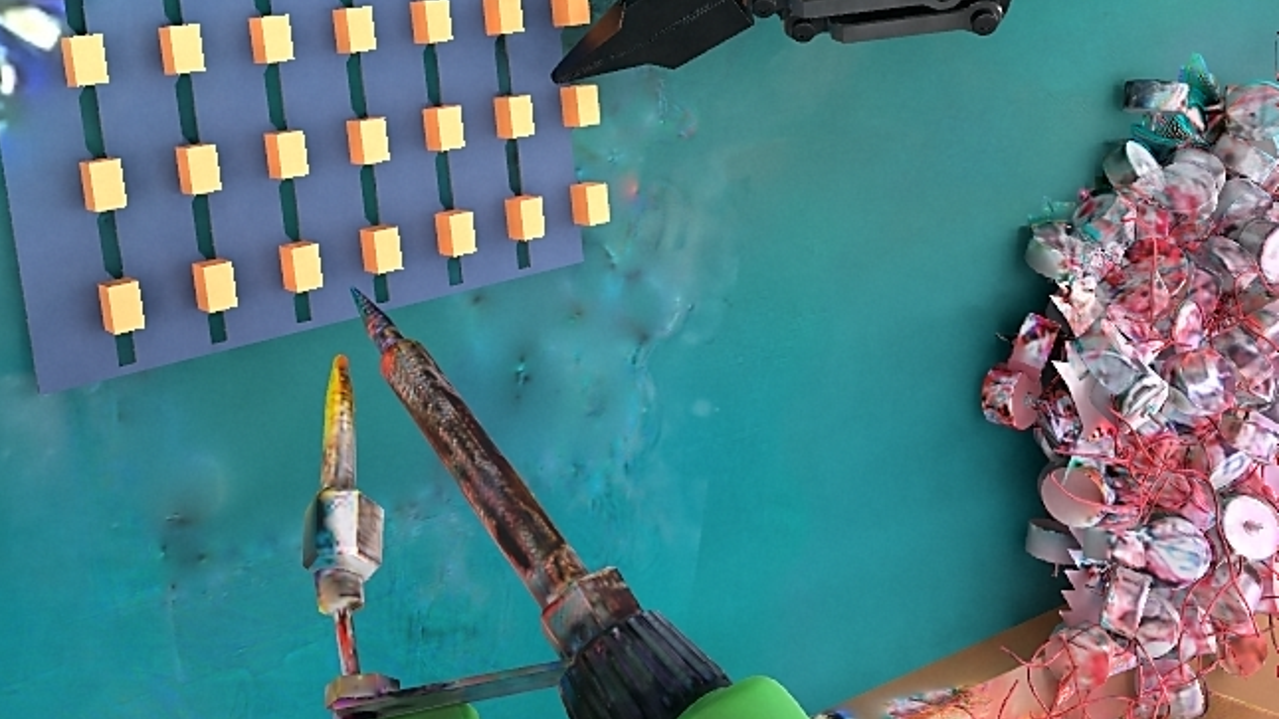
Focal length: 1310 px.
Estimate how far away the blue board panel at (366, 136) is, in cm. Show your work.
Physical size ≈ 16.7 cm
Edge pixels: (8, 194), (597, 99)
Size in pixels = √((597 - 8)² + (194 - 99)²) = 597 px
Distance from the camera = focal length · physical size / size in pixels = 1310 · 16.7 / 597 = 36.6 cm
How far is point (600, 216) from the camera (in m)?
0.395
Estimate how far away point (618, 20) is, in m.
0.365
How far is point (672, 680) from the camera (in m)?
0.153
